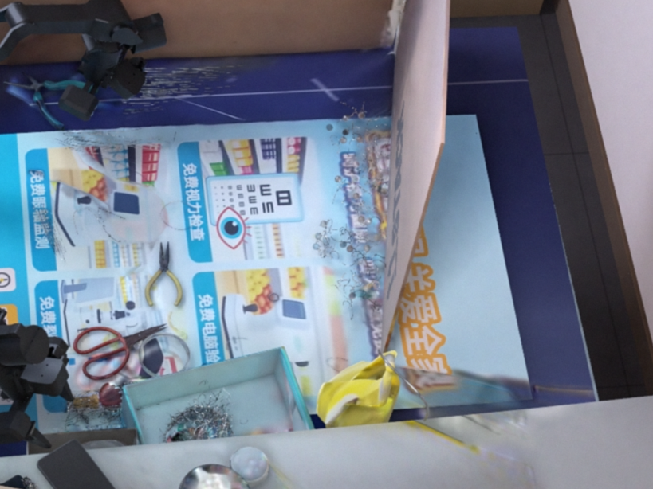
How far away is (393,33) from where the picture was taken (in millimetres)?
4001

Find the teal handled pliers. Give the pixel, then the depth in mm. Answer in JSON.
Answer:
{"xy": [37, 100], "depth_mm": 3865}

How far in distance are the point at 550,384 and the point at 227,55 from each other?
0.872 m

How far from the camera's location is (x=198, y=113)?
3.909m

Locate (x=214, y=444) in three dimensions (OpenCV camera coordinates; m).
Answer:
(-0.173, 0.310, 3.328)

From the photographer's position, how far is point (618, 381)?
14.988 feet

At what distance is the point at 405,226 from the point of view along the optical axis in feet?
11.577

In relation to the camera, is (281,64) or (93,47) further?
(281,64)

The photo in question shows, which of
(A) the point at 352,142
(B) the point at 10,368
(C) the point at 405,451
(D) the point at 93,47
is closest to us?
(B) the point at 10,368

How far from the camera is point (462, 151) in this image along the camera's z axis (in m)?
3.930

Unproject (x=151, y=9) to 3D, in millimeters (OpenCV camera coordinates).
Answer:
(-314, -421, 3837)

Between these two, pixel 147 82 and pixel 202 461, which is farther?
pixel 147 82

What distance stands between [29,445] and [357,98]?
0.979m

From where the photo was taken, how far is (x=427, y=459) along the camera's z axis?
11.011ft

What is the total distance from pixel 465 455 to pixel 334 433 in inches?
8.20

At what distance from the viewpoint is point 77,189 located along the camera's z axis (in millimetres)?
3787

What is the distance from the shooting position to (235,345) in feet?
11.997

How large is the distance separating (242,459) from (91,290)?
54.5 centimetres

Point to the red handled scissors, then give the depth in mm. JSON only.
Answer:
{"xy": [134, 338], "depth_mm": 3634}
